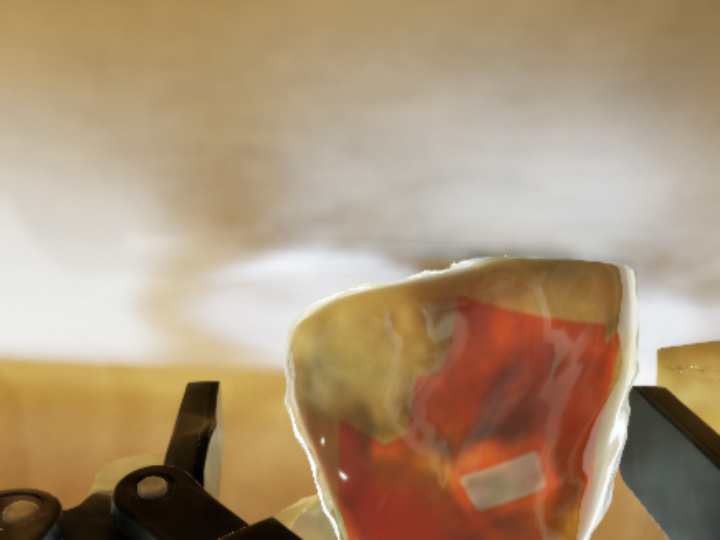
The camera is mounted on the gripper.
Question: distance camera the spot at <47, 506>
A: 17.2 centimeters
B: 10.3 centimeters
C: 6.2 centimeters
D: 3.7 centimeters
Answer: B: 10.3 centimeters

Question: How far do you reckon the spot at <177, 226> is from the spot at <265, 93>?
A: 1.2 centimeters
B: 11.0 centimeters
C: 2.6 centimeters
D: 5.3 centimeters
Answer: D: 5.3 centimeters

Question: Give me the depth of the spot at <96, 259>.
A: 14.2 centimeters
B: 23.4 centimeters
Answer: A: 14.2 centimeters

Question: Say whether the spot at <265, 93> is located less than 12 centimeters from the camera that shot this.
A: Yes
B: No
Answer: A: Yes

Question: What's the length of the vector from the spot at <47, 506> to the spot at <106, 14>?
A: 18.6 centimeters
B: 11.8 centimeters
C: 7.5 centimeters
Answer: C: 7.5 centimeters

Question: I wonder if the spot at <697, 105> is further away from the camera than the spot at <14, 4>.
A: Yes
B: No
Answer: A: Yes

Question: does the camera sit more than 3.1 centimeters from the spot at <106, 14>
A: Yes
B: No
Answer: A: Yes

